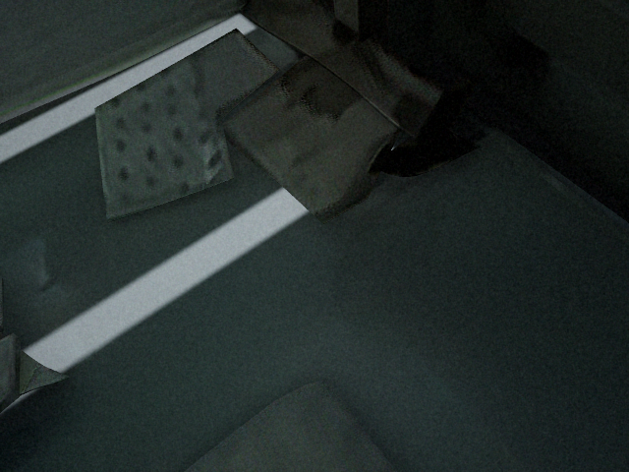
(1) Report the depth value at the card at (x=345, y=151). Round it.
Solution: 0.45 metres
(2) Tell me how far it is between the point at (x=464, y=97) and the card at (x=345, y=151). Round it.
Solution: 0.12 metres
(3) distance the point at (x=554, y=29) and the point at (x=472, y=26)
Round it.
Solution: 0.10 metres
